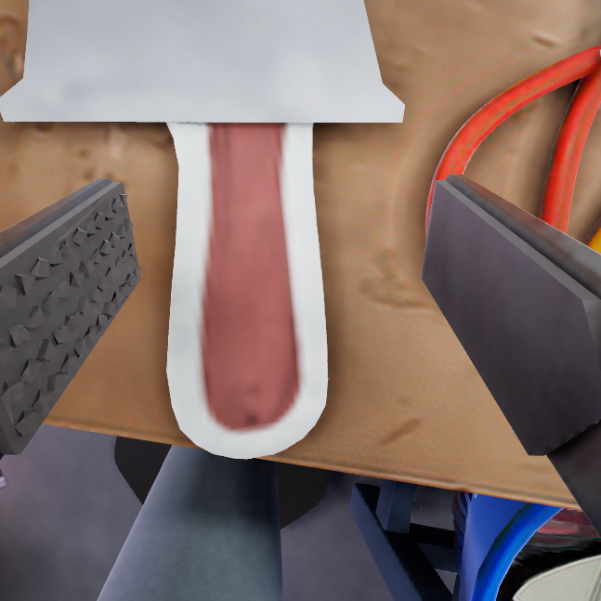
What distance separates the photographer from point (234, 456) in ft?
0.500

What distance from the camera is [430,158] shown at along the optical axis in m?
0.150

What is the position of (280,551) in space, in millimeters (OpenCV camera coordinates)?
(-25, 267, 481)

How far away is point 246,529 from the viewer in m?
0.432

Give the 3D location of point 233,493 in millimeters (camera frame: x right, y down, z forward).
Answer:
(-76, 206, 473)

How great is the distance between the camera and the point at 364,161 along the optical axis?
0.485 ft

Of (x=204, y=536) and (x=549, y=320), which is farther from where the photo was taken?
(x=204, y=536)

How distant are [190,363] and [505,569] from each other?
0.245 m

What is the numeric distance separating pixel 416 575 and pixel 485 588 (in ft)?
1.547

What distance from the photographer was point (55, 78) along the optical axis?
11.8 centimetres

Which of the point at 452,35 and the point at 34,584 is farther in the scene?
the point at 34,584

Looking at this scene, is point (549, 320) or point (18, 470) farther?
point (18, 470)

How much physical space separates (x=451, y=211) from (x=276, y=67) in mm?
83

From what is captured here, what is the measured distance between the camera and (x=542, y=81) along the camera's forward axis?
14.0 cm

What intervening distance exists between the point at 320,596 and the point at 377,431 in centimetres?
98.3

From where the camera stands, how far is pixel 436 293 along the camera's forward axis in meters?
0.089

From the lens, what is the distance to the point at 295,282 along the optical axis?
0.455 ft
